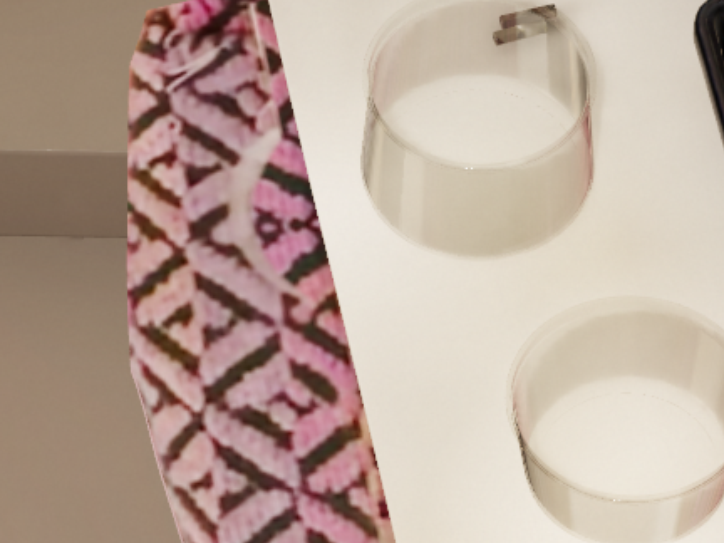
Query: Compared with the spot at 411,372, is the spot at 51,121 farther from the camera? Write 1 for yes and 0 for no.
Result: 1
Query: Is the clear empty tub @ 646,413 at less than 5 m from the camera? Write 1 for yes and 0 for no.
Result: 1
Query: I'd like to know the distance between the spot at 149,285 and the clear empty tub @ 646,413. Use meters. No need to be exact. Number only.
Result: 0.2
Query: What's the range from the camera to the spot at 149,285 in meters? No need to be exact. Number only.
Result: 2.7
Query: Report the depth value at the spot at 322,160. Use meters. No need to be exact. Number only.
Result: 2.7
